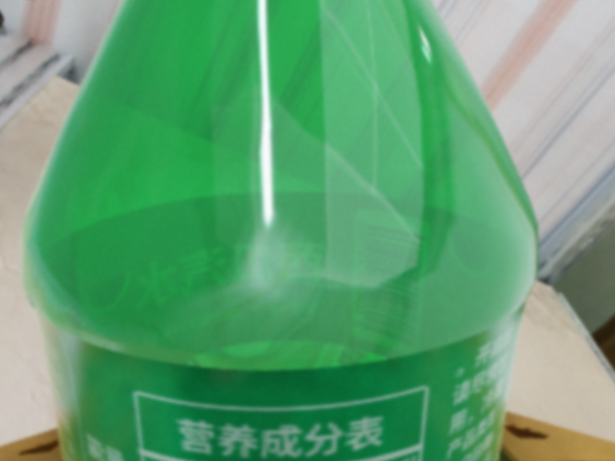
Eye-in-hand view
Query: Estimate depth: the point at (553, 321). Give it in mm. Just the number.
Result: 675
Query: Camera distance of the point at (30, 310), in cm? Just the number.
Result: 31.2
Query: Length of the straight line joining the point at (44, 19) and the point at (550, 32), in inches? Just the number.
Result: 23.2
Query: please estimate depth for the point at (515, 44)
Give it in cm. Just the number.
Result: 63.8
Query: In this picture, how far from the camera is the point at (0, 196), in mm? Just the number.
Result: 374
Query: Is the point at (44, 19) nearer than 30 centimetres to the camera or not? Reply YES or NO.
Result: NO
